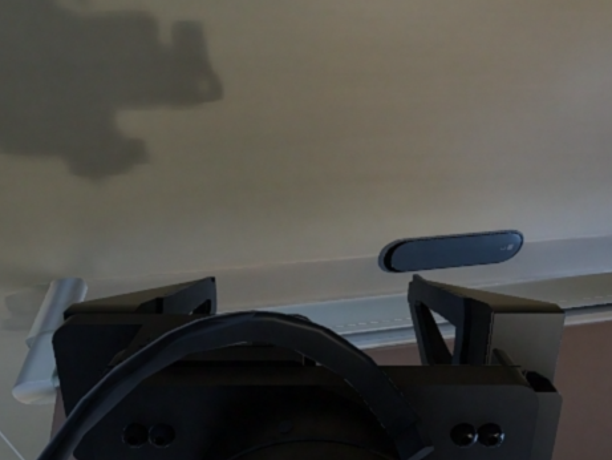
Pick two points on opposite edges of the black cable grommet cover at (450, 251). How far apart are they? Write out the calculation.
Real span: about 19.2 cm
Edge pixels: (390, 257), (520, 245)
Span in the image = sqrt((520 - 390)^2 + (257 - 245)^2) = 131 px
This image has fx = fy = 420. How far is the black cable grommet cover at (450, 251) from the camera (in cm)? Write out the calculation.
Distance from the camera = focal length * real span / span in the image = 420 * 19.2 / 131 = 61.6 cm
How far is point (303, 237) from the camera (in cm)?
52.8
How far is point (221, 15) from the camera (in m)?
0.36
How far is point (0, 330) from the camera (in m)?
0.54
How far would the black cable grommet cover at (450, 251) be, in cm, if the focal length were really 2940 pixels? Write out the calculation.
Distance from the camera = focal length * real span / span in the image = 2940 * 19.2 / 131 = 430.9 cm
